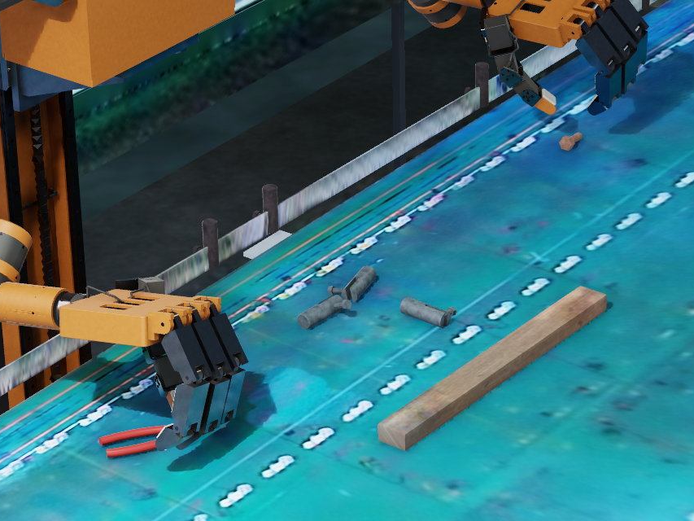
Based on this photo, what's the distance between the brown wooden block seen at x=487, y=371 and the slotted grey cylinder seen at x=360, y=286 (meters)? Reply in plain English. The straight-line distance between the brown wooden block seen at x=487, y=371 and the slotted grey cylinder seen at x=360, y=286 is 0.28 m.
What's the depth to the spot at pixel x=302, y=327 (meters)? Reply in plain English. The distance from the camera to the spot at pixel x=302, y=327 is 3.55 m.
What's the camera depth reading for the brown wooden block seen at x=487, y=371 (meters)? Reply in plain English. The range from the camera to the brown wooden block seen at x=487, y=371 is 3.39 m.
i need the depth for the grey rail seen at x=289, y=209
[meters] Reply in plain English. From the look of it, the grey rail seen at x=289, y=209 is 3.85 m from the camera.
